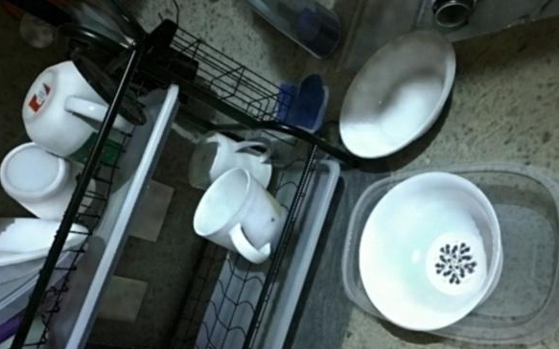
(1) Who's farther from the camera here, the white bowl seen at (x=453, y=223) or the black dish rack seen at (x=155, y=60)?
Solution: The black dish rack
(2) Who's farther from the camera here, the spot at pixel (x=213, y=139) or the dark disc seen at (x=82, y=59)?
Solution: The spot at pixel (x=213, y=139)
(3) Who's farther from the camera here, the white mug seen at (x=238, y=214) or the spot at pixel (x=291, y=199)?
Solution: The spot at pixel (x=291, y=199)
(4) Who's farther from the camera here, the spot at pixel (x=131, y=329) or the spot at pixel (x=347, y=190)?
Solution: The spot at pixel (x=131, y=329)
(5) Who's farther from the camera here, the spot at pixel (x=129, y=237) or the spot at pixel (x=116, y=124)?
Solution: The spot at pixel (x=129, y=237)
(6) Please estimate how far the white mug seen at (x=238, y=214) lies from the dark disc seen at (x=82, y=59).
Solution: Approximately 24.5 centimetres
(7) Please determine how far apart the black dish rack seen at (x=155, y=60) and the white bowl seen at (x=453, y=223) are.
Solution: Approximately 39.0 centimetres
